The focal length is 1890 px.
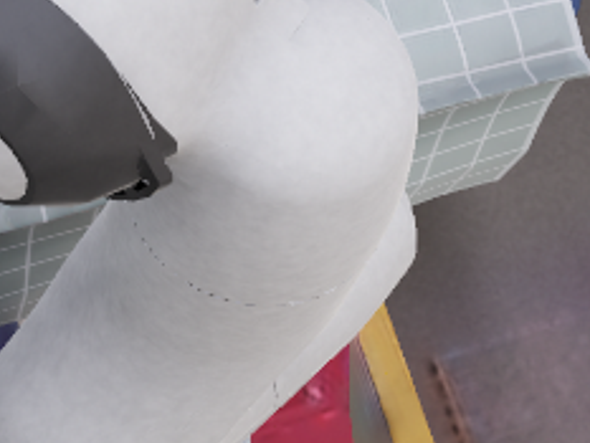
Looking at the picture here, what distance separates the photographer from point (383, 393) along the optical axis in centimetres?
175.8

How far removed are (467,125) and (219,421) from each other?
2.272ft

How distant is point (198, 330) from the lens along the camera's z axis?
77.6 centimetres

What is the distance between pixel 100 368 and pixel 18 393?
0.049 m

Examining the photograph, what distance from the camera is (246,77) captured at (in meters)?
0.654

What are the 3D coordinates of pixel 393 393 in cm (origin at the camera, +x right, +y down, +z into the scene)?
(9.2, 16.0, 176.0)

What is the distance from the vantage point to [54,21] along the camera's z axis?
1.903 ft

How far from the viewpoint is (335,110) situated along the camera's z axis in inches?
25.91

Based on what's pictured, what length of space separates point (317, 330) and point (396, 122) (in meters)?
0.163

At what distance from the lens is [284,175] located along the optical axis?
2.163 feet

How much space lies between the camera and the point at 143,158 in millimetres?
622

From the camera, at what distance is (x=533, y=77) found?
1.422 m

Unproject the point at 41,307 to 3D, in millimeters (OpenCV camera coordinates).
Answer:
(-115, 39, 874)

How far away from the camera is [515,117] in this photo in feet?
5.005

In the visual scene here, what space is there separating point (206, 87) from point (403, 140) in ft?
0.263

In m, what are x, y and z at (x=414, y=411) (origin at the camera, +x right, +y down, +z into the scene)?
(0.111, 0.177, 1.759)
